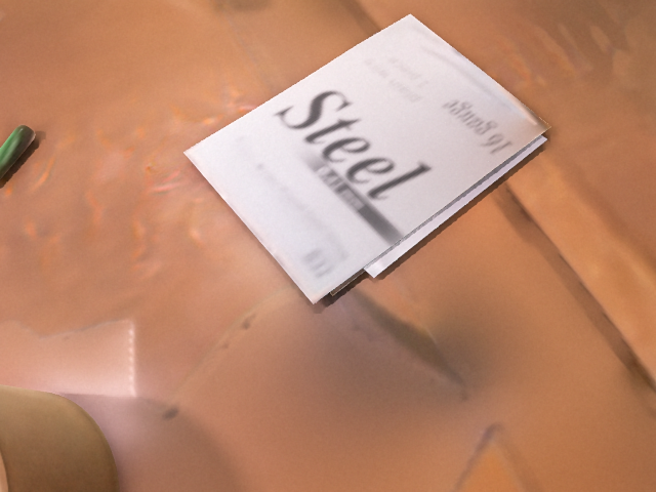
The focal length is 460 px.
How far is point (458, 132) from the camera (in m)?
0.22
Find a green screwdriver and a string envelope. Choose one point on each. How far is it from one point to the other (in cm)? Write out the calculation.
Green screwdriver: pixel (12, 141), depth ≈ 23.8 cm
String envelope: pixel (394, 92), depth ≈ 23.5 cm
Offset in the image plane ≈ 20.0 cm
Depth offset = 23.8 - 23.5 = 0.3 cm
Distance = √(offset in the image plane² + depth offset²) = √(20.0² + 0.3²) = 20.0 cm
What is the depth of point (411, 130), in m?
0.23
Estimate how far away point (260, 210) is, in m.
0.21
